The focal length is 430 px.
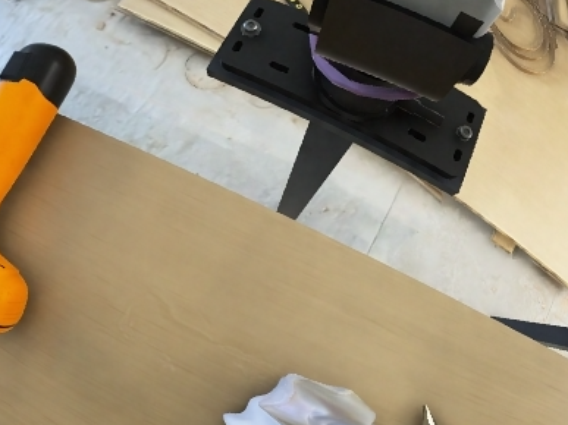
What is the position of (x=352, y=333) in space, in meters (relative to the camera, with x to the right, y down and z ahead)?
(0.048, 0.082, 0.281)

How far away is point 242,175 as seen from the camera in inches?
42.13

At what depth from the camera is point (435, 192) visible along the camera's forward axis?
1104 millimetres

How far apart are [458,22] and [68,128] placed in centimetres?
26.9

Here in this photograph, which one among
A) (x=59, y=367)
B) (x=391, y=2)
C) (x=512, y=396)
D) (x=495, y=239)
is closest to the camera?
(x=391, y=2)

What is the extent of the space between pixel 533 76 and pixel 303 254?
4.050 feet

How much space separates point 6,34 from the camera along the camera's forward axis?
1087 millimetres

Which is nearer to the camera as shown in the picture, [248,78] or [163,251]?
[163,251]

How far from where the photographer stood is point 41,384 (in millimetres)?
258

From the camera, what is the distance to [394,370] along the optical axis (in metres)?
0.280

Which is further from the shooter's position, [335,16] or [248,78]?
[248,78]

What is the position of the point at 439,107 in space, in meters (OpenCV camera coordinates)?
(0.117, -0.080, 0.302)

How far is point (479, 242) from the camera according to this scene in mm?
1094

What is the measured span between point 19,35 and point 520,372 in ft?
4.816

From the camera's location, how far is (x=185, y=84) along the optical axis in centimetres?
109.7

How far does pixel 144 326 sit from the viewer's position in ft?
0.890

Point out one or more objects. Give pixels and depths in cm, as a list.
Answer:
- large light wood panel (534, 123): 111.0 cm

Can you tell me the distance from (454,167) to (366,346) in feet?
0.472
